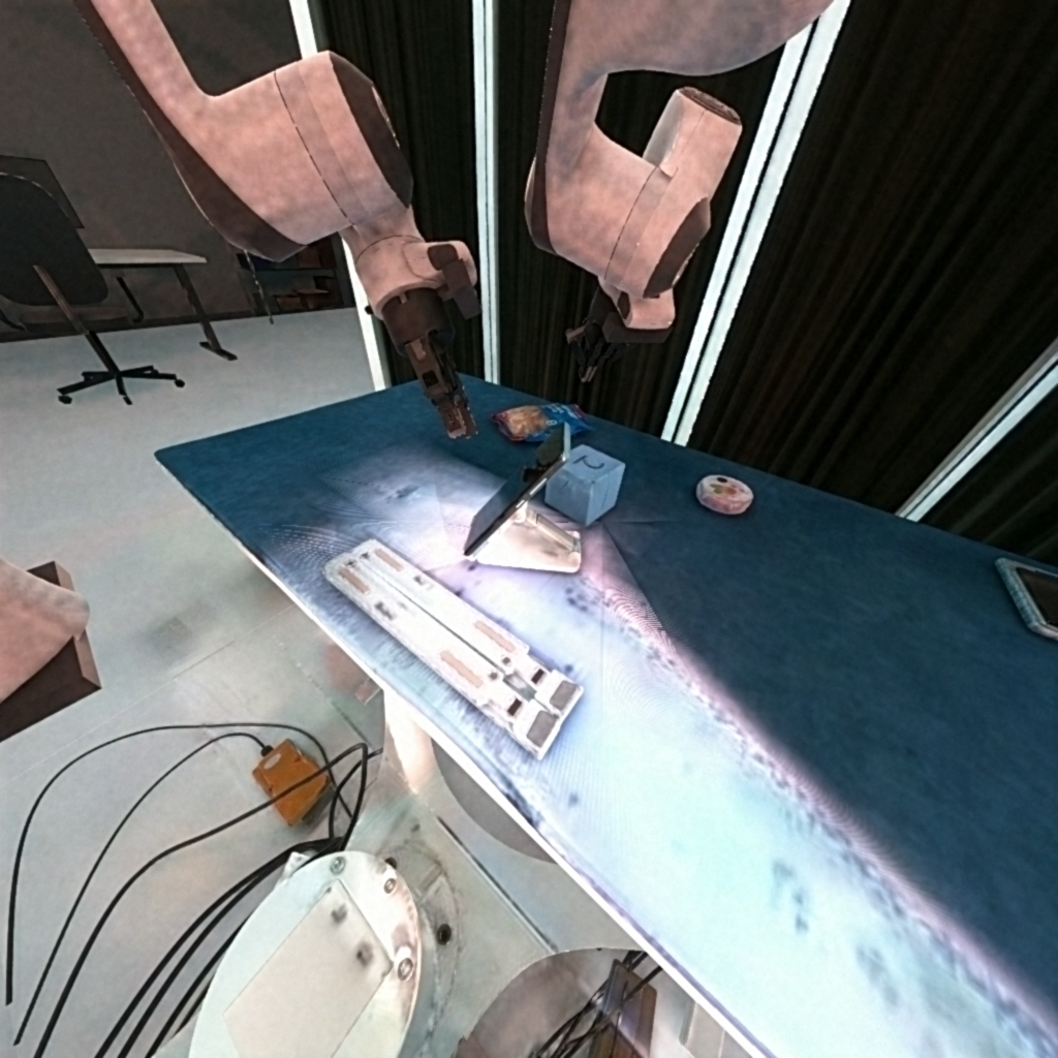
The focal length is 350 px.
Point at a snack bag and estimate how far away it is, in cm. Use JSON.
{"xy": [535, 421], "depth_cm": 61.6}
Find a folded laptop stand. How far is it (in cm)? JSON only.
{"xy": [456, 640], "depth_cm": 30.1}
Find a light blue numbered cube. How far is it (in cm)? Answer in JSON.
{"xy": [574, 492], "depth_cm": 43.4}
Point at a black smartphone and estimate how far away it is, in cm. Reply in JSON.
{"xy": [551, 449], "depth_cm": 32.3}
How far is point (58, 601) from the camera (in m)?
0.284
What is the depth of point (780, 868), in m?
0.214
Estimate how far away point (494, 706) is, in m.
0.261
